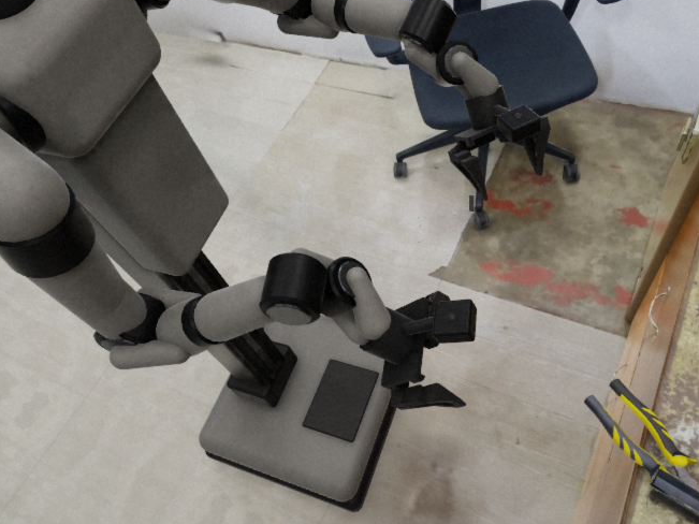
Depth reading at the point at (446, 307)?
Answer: The point at (446, 307) lies at roughly 23.1 in from the camera.
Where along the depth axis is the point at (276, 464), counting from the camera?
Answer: The picture puts the point at (276, 464) at a depth of 56.3 in.
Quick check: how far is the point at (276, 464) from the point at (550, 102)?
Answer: The point at (276, 464) and the point at (550, 102) sit about 47.7 in from each other.
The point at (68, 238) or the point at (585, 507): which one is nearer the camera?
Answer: Between the point at (68, 238) and the point at (585, 507), the one closer to the camera is the point at (68, 238).
